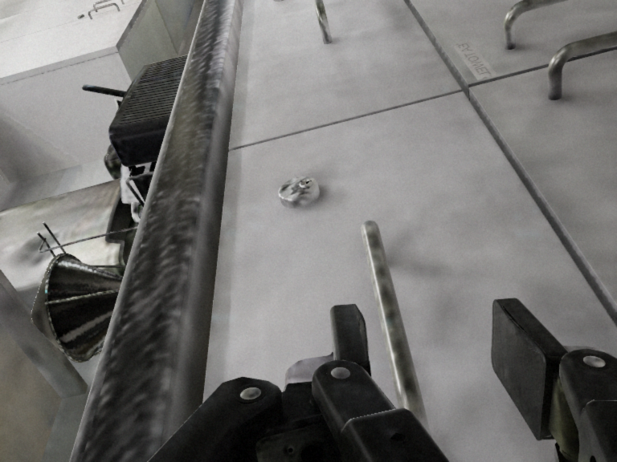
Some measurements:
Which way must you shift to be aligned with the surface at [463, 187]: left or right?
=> Right.
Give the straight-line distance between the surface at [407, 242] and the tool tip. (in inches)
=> I'd put it at 4.5 inches.
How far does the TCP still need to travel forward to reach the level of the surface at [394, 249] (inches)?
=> Estimated 4.4 inches.
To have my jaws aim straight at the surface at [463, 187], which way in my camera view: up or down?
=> Nudge it up.
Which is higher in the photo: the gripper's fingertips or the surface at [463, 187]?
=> In the photo, the surface at [463, 187] appears higher than the gripper's fingertips.
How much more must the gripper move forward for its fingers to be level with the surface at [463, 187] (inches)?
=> 5.6 inches along the approach axis.
